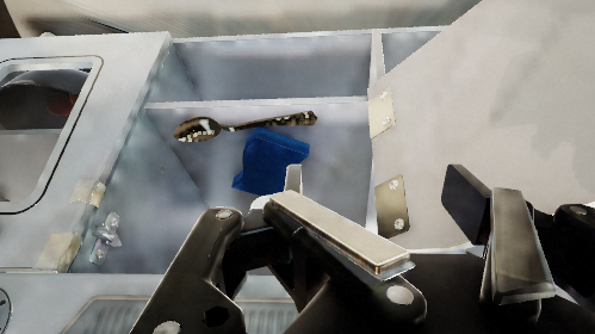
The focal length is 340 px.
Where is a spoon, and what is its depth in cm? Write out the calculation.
Position in the image: (184, 131)
Edges: (175, 130), (315, 122)
Apparent span = sqrt((315 - 175)^2 + (130 - 122)^2) = 140 px
Physical span: about 14.8 cm
Distance = focal length * physical span / apparent span = 340 * 14.8 / 140 = 35.9 cm
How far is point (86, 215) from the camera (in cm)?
27.3
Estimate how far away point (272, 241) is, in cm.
11.6
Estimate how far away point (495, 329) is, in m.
0.074
